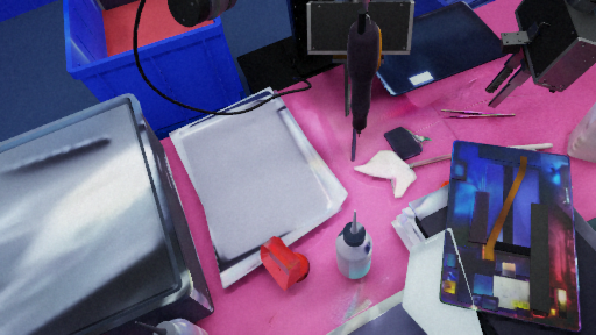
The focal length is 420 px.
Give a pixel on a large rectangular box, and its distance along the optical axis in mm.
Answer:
[184, 300], 516 mm

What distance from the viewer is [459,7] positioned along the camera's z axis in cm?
86.5

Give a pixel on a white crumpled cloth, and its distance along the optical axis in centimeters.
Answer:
(401, 179), 67.6 centimeters

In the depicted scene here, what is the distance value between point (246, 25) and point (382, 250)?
1669 mm

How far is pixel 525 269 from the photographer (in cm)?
51.7

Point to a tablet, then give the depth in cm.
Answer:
(491, 205), 56.3 cm

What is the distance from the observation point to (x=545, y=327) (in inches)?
19.19

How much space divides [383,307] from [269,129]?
0.350 m

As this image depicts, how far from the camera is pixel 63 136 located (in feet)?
2.097

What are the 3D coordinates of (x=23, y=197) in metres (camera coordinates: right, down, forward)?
(-0.390, 0.042, 0.590)

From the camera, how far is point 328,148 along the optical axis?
2.417 feet

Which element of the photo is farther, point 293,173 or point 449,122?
point 449,122

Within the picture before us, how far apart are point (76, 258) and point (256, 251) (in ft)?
0.789

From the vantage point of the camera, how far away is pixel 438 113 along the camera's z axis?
2.455ft

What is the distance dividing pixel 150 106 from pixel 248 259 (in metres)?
0.797

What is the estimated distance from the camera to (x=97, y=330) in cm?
47.9

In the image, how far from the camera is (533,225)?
1.778ft

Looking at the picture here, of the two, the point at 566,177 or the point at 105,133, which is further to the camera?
the point at 105,133

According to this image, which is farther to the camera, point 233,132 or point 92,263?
point 233,132

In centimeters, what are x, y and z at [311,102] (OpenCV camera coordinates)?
(2.6, -12.3, 79.3)
